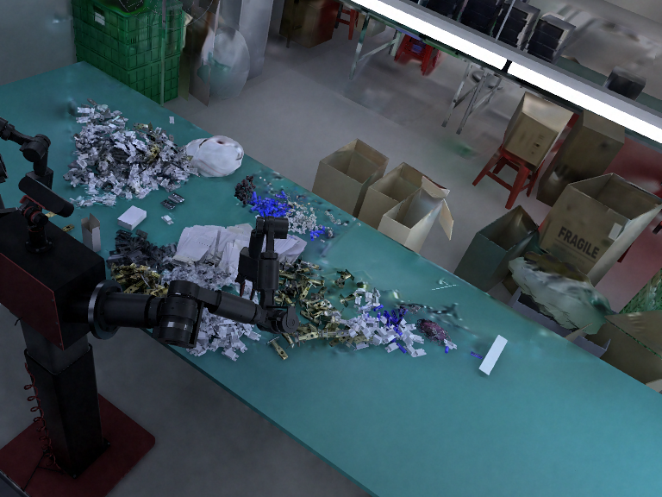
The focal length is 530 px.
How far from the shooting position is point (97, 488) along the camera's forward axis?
86.28 inches

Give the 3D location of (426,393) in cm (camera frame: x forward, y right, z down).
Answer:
(205.2, 37.0, 56.4)

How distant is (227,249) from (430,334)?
0.944m

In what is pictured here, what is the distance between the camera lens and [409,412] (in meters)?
1.975

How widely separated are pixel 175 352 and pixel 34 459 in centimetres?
88.3

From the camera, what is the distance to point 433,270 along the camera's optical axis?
8.470ft

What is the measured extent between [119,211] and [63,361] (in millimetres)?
838

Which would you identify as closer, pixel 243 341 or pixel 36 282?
pixel 36 282

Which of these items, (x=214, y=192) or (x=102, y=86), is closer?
(x=214, y=192)

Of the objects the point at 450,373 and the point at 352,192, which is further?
the point at 352,192

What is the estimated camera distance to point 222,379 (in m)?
1.891

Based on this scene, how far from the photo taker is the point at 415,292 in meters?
2.441

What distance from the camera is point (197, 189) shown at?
8.534ft

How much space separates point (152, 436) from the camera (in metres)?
2.399

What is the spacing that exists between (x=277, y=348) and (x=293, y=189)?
102.7 cm

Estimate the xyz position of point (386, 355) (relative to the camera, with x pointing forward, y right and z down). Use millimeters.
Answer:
(2142, 225, 431)

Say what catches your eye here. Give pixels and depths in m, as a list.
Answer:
- white plastic bag (209, 160): 2.581 m

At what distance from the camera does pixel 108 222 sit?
2.304 metres
